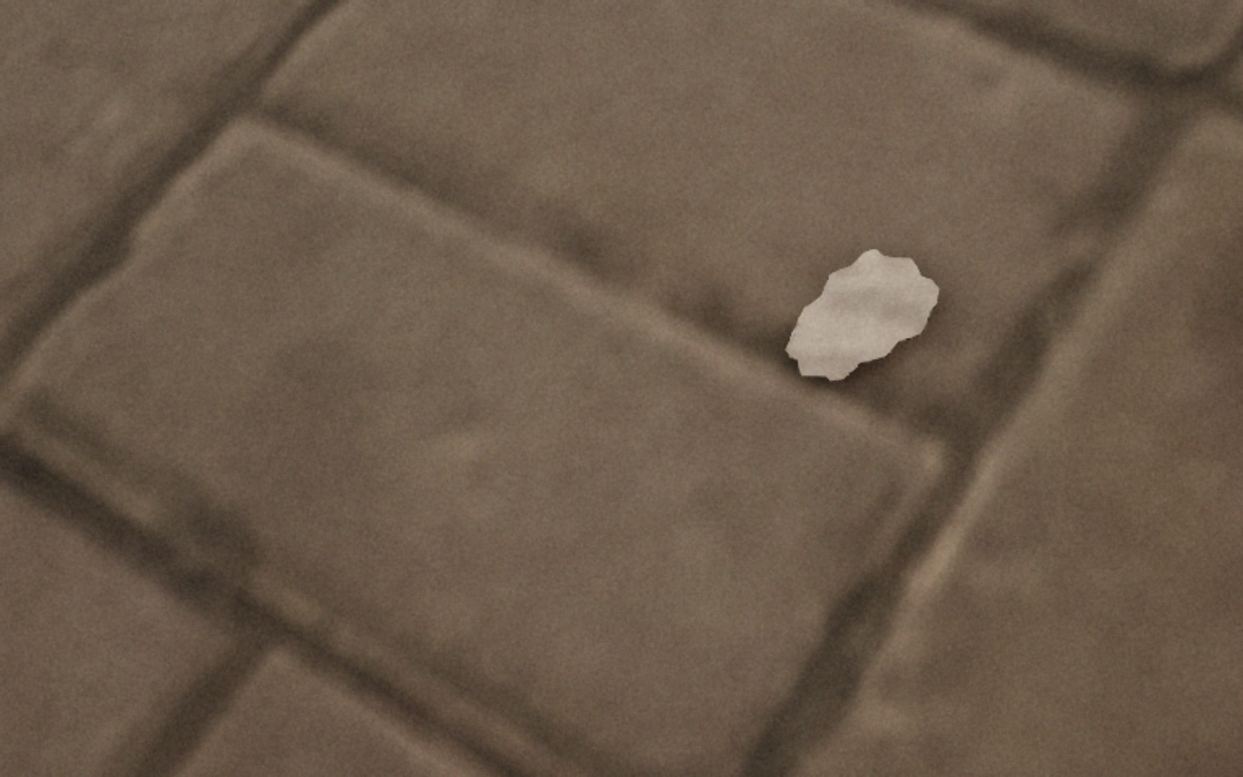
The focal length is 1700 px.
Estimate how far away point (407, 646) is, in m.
0.34
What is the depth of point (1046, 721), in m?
0.31
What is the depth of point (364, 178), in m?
0.40
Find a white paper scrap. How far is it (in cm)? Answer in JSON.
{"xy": [865, 321], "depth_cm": 35.4}
